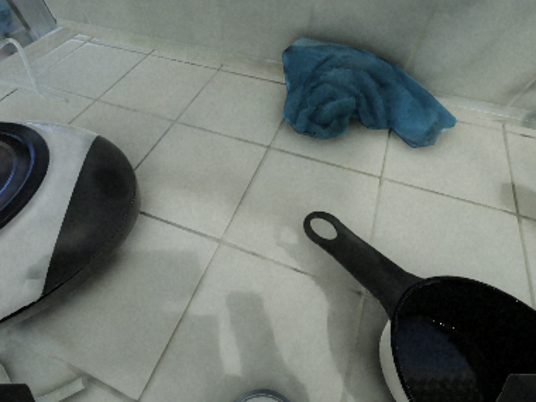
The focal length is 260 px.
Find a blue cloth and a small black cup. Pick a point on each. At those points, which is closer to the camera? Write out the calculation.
Blue cloth: at (408, 109), depth ≈ 26.3 cm
Small black cup: at (459, 380), depth ≈ 15.7 cm
Compare the depths: 15.7 < 26.3
Answer: small black cup
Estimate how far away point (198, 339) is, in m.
0.173
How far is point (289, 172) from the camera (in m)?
0.250
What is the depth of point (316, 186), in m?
0.240
